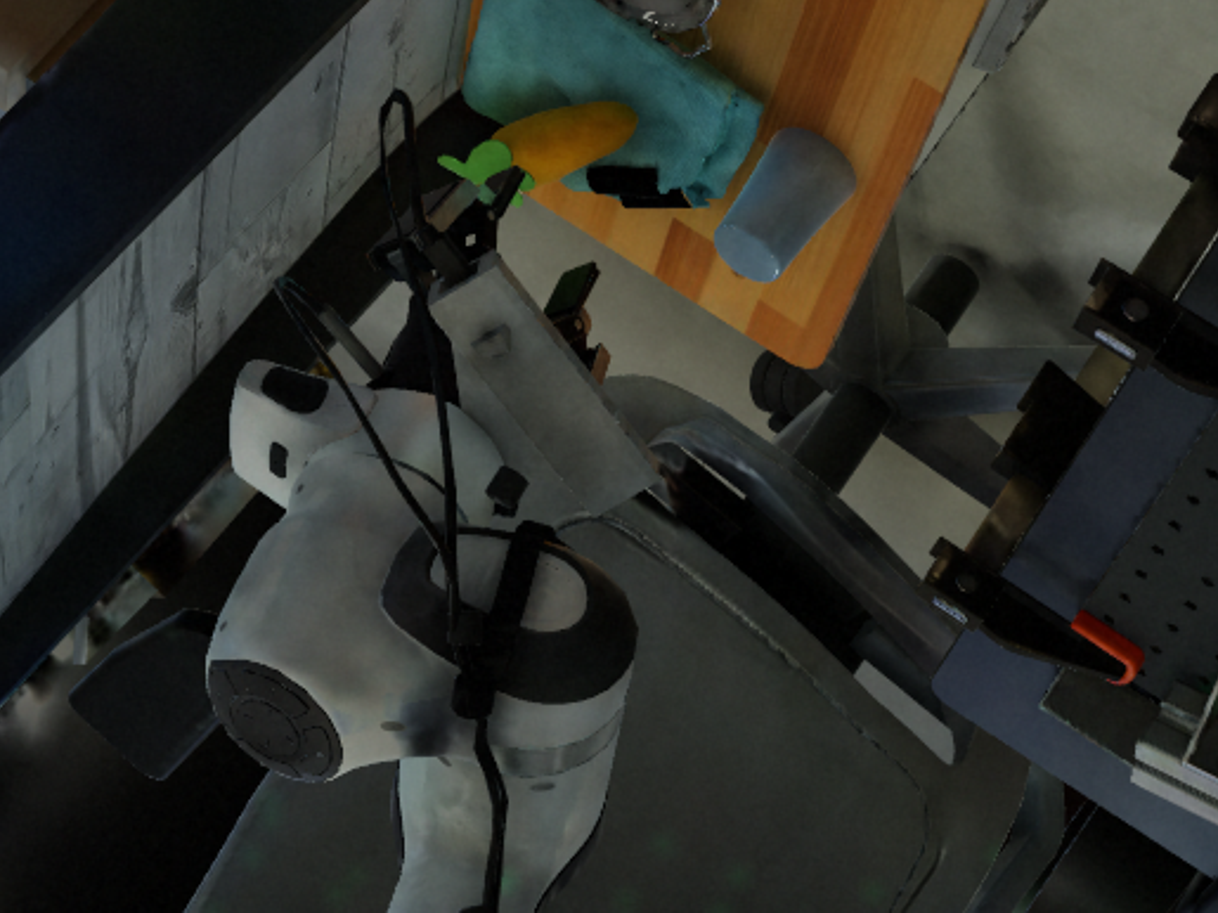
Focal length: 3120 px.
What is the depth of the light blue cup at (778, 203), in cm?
153.1
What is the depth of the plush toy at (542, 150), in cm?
165.2
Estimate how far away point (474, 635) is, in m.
1.30
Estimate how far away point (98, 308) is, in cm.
138.2
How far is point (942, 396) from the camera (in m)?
2.45
